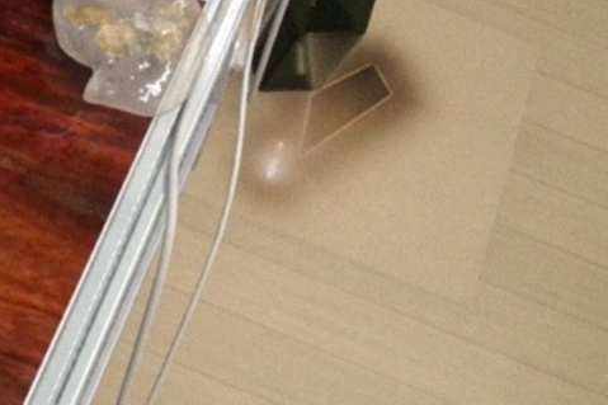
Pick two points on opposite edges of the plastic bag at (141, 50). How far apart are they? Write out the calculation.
Actual size ~ 15.5 cm
Edges: (68, 55), (202, 47)
Size in the image = sqrt((202 - 68)**2 + (55 - 47)**2) = 134 px
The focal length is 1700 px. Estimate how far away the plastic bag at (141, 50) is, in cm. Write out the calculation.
Depth = focal length * actual size / size in the image = 1700 * 15.5 / 134 = 196.6 cm
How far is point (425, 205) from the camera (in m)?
2.874
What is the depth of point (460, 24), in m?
3.138
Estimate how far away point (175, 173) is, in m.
1.903
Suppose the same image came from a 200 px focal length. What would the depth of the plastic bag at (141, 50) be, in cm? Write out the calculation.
Depth = focal length * actual size / size in the image = 200 * 15.5 / 134 = 23.1 cm
